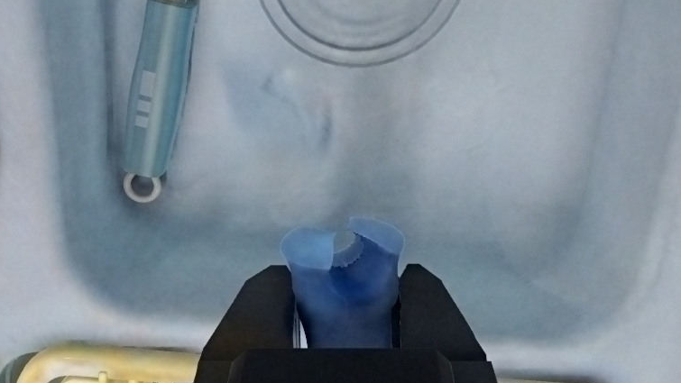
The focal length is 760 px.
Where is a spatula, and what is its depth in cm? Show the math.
Pixel: (154, 145)
Opposite edges: (141, 32), (191, 41)
Span in the image = √((191 − 141)² + (41 − 32)²) = 51 px
Actual span ≈ 1.6 cm
Depth = focal length × actual span / span in the image = 760 × 1.6 / 51 = 23.8 cm
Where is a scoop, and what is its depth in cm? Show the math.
Pixel: (367, 274)
Opposite edges: (292, 282), (398, 282)
Span in the image = 398 − 292 = 106 px
Actual span ≈ 2.1 cm
Depth = focal length × actual span / span in the image = 760 × 2.1 / 106 = 15.1 cm
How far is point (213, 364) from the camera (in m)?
0.129
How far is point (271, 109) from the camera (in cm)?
26.1
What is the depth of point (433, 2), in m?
0.253
